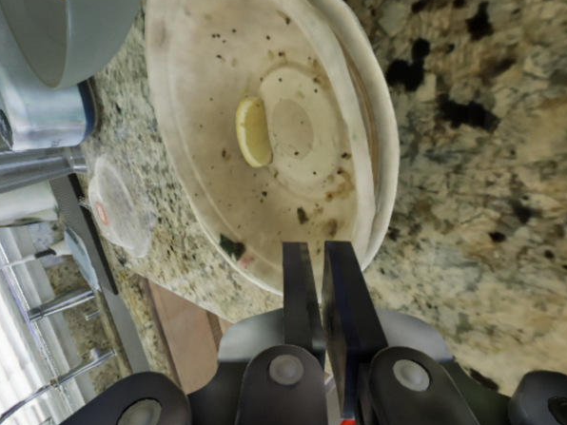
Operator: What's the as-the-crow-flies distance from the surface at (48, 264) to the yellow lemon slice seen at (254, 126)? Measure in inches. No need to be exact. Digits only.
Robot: 51
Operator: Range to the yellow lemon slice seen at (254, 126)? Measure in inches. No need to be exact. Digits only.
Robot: 9
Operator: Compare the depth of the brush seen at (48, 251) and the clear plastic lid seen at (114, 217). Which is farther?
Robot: brush
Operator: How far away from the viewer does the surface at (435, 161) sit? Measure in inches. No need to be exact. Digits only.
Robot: 7
